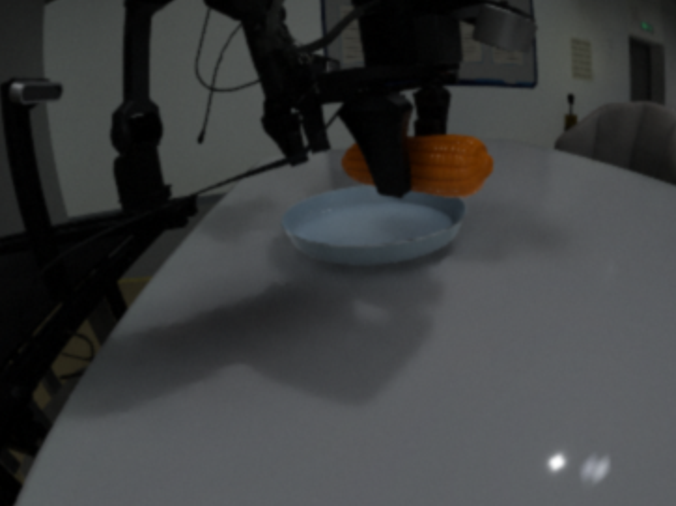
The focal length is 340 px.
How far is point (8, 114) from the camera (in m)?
0.227
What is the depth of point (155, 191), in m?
0.540
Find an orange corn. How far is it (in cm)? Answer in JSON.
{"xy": [471, 161], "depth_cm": 20.9}
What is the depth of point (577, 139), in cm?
91.1
